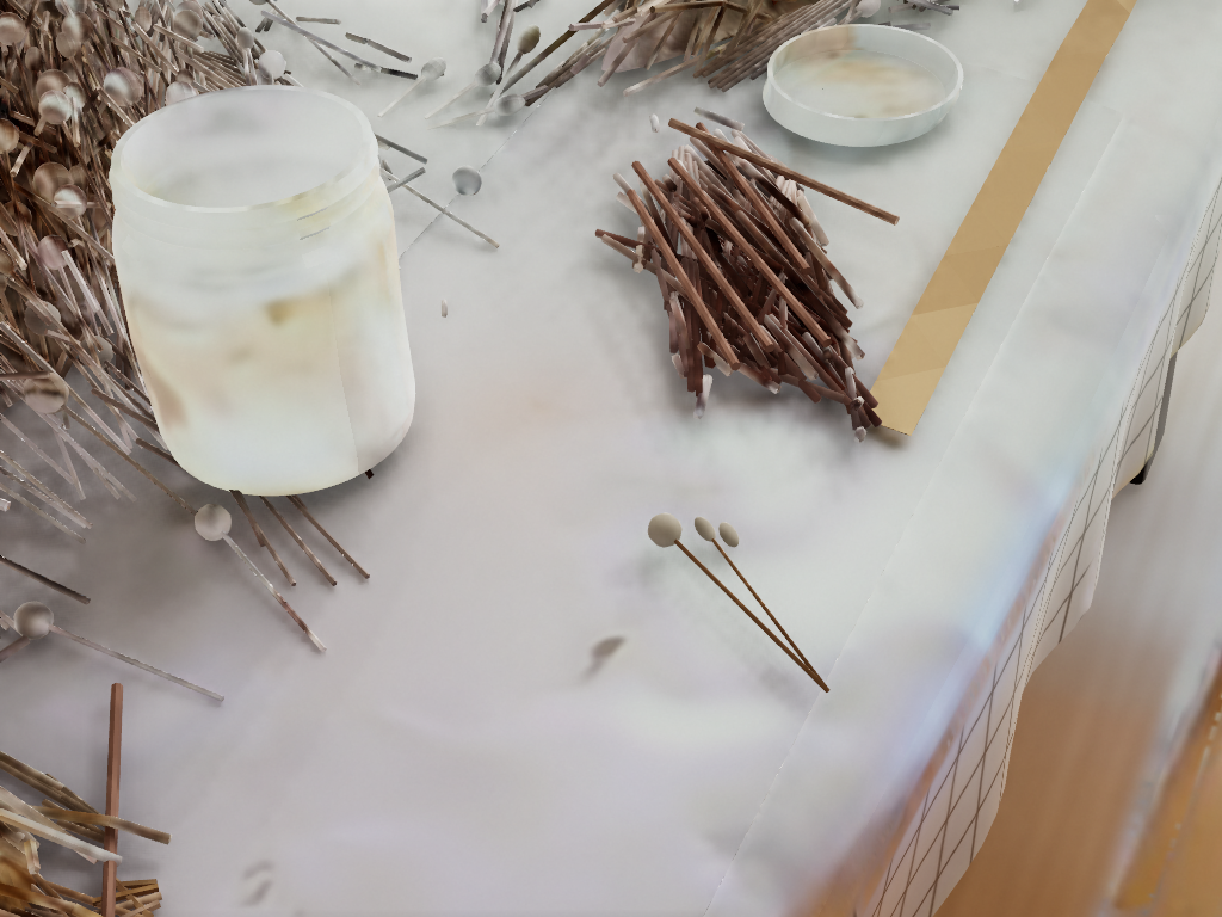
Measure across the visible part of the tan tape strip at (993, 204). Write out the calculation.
Physical size ≈ 1.5 cm
Edge pixels: (976, 195), (1021, 219)
Apparent size = √((1021 - 976)² + (219 - 195)²) = 51 px
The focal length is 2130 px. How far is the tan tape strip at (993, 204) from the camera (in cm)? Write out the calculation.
Depth = focal length · physical size / apparent size = 2130 · 1.5 / 51 = 62.6 cm
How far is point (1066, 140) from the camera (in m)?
0.624
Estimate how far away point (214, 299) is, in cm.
45.6
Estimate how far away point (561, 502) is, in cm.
49.8
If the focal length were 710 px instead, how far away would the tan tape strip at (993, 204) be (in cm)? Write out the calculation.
Depth = focal length · physical size / apparent size = 710 · 1.5 / 51 = 20.9 cm
